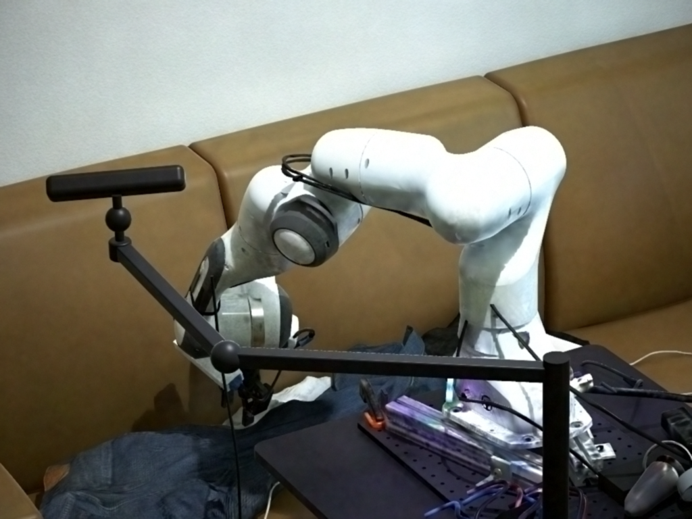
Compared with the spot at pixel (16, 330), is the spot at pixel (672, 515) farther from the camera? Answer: no
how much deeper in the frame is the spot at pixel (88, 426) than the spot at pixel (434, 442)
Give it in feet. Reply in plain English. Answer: Seen from the camera, the spot at pixel (88, 426) lies further off than the spot at pixel (434, 442) by about 2.0 ft.
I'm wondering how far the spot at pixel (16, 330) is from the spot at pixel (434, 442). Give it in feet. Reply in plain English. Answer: A straight line from the spot at pixel (434, 442) to the spot at pixel (16, 330) would be 2.8 ft long.
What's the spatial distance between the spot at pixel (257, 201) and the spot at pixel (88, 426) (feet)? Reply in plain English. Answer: The distance from the spot at pixel (257, 201) to the spot at pixel (88, 426) is 2.2 ft.
